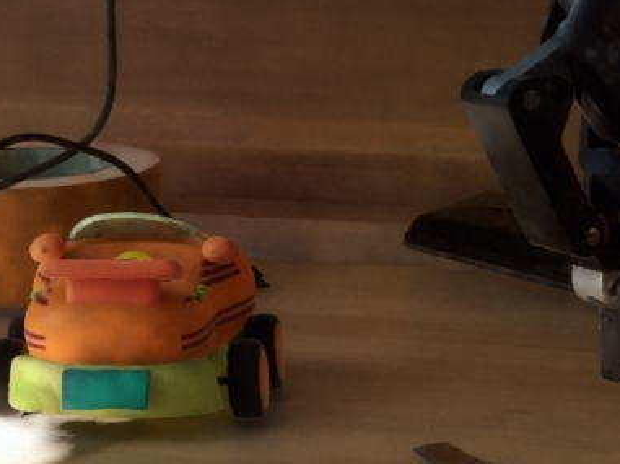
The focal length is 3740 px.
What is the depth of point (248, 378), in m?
1.285
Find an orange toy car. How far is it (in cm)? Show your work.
Location: (132, 292)
Edge pixels: (15, 314), (276, 316)
Span in pixels = √((276 − 15)² + (316 − 314)²) = 261 px
Physical span ≈ 9.5 cm
Distance = focal length × physical span ÷ span in pixels = 3740 × 9.5 ÷ 261 = 136.1 cm
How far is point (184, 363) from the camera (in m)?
1.272
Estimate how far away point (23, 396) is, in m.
1.279
